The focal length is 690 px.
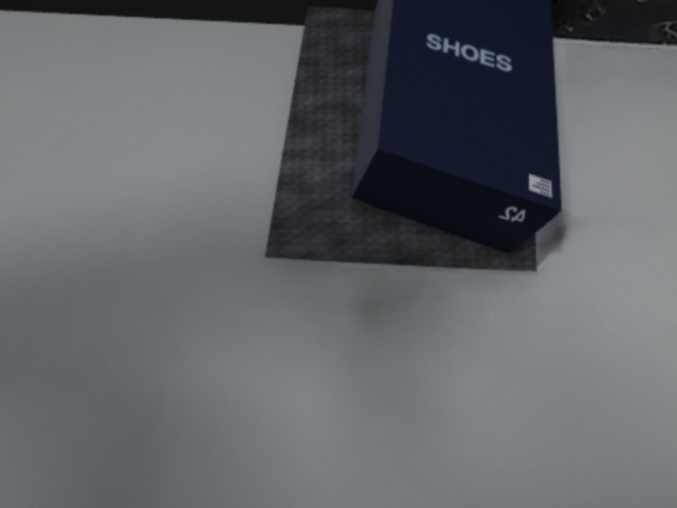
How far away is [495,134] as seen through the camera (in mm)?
681

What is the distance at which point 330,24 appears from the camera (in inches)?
36.33

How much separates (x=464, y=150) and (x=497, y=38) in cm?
15.9

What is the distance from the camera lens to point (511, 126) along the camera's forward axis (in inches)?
26.96

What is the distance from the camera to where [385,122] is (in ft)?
2.284

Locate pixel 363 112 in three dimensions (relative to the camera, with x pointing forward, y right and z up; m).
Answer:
(0.832, 0.030, 0.172)

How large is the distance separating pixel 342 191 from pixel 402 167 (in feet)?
0.398

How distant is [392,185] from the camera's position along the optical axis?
72.1 centimetres

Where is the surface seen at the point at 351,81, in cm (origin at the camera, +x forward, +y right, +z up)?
(87.2, 1.7, 21.9)

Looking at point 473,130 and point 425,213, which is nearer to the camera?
point 473,130

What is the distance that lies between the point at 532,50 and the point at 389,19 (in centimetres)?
16.4

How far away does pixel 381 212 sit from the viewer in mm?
773

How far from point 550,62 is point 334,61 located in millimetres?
288

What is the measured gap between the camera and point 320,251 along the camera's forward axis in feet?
2.470

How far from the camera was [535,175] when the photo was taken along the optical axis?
2.147 ft

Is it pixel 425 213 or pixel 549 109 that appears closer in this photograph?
pixel 549 109
